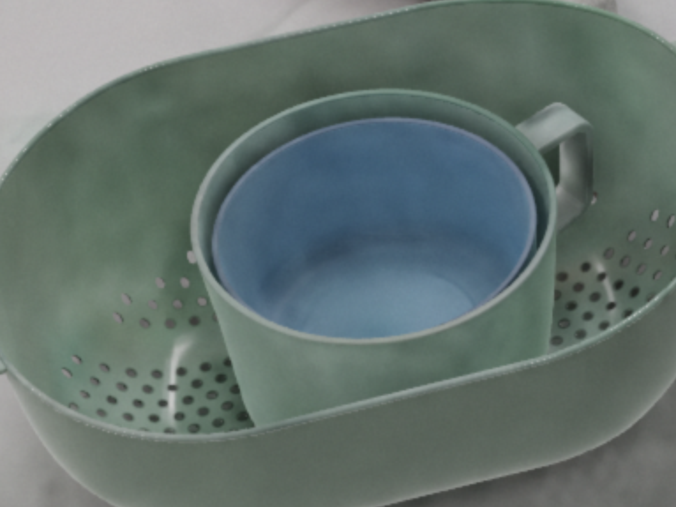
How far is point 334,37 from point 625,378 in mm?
181

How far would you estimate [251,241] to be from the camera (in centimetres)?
116.9

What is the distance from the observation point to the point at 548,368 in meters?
1.065

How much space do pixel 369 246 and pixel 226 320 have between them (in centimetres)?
10.0

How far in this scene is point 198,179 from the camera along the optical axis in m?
1.214

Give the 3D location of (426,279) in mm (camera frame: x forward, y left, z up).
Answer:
(1184, -32, -10)

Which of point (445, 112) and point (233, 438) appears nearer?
point (233, 438)

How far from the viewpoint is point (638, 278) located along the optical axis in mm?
1194

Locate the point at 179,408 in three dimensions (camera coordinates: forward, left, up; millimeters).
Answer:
(1196, 58, -57)

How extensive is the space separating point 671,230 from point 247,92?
6.39 inches

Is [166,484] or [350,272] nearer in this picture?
[166,484]

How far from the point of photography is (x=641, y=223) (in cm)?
120.1

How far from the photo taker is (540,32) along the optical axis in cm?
118.8

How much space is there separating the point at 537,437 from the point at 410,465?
4.4 cm

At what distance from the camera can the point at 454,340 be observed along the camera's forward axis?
108.8cm

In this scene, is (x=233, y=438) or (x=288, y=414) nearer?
(x=233, y=438)

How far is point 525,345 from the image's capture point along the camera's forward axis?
1121 millimetres
